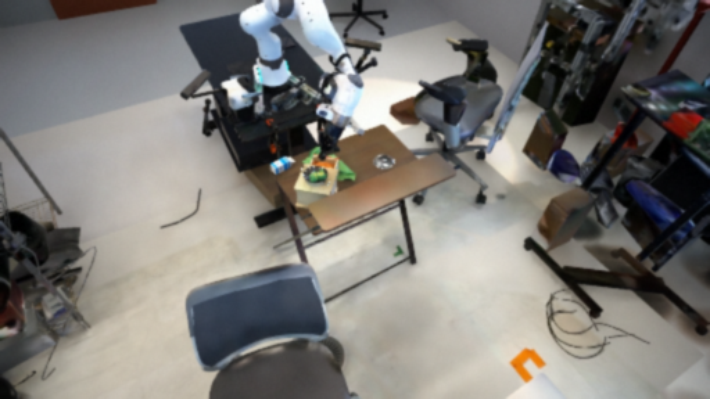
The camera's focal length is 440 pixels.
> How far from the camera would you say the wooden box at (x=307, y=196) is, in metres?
1.77
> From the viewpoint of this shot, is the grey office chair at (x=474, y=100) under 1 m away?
Nope.
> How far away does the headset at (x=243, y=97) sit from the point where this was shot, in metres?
2.00
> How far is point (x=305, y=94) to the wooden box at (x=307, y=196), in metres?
0.69
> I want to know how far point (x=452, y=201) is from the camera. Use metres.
2.83
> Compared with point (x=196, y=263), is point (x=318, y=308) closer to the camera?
Yep.
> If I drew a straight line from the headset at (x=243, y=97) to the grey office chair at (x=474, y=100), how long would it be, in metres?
1.40
